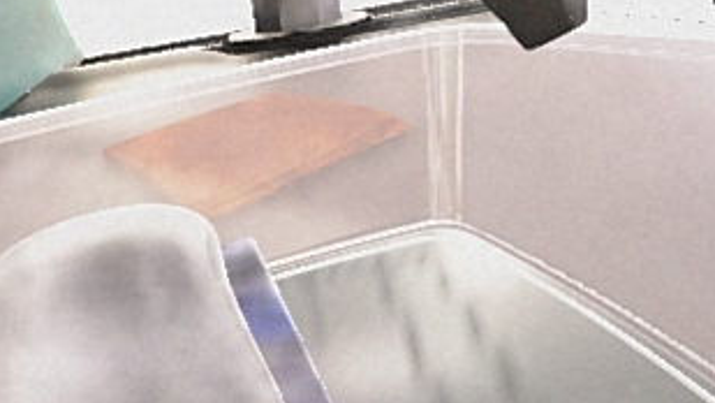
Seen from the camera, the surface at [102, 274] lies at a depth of 78 mm.
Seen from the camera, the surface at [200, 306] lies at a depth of 80 mm.
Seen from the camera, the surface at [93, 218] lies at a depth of 97 mm.
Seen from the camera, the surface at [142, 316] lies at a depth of 73 mm.
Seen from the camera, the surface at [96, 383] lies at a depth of 64 mm.
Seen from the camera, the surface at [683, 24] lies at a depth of 467 mm.
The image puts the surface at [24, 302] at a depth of 72 mm.
